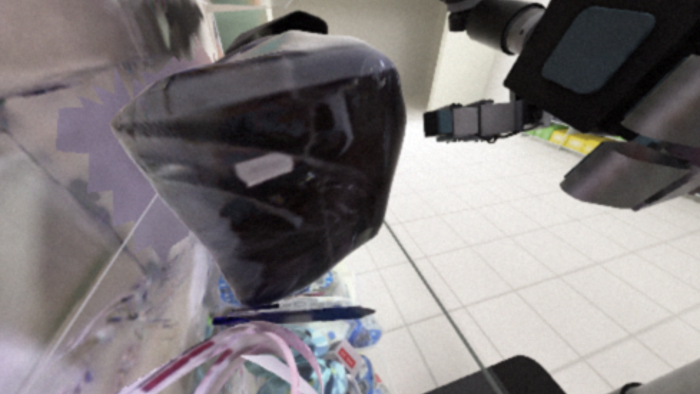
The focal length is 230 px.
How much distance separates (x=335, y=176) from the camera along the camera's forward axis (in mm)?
143

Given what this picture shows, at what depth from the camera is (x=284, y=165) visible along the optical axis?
0.379 ft

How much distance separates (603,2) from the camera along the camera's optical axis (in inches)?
7.56

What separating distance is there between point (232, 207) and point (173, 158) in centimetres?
3.4

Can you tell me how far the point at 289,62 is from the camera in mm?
85

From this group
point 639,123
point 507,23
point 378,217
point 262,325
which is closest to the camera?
point 639,123

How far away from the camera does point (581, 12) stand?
20.3 cm

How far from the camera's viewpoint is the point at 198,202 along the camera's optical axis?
4.47 inches

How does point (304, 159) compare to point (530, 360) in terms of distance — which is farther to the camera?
point (530, 360)

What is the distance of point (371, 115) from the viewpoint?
125mm

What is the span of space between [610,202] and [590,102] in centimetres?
13.9

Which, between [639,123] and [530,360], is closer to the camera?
[639,123]

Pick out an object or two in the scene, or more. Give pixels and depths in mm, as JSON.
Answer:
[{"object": "blue pen", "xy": [272, 318], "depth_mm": 175}, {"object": "dark glossy package", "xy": [294, 192], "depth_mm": 132}]

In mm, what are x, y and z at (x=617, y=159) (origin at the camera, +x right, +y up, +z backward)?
(109, 15, -98)

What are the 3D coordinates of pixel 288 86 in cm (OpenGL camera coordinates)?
(-2.5, 4.3, -8.9)

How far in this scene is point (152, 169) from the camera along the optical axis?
0.104 metres

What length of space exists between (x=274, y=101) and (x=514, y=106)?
0.278m

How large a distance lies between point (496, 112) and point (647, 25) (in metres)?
0.105
